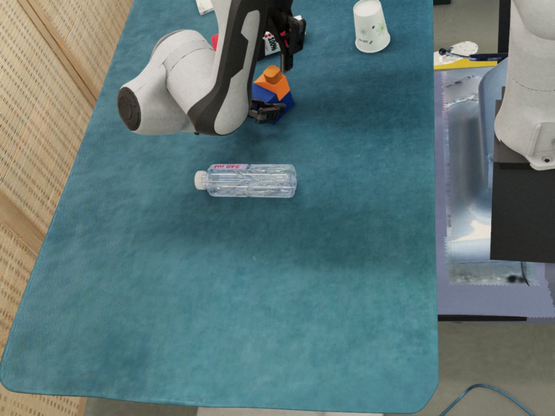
Question: Estimate the true distance between point (x=47, y=0) and the orange toy block at pixel (x=272, y=77). Measure in centimeters. A rough figure will do.
Answer: About 87 centimeters.

Question: Tell me how far into the scene point (x=13, y=258) sits, measured from the camera. Measure in centimeters. A rough figure will do.
Answer: About 157 centimeters.

Question: how far is it point (x=13, y=258) to the clear plastic water bottle at pixel (x=228, y=175)
Measure in centimeters. A rough figure will do.
Answer: About 71 centimeters.

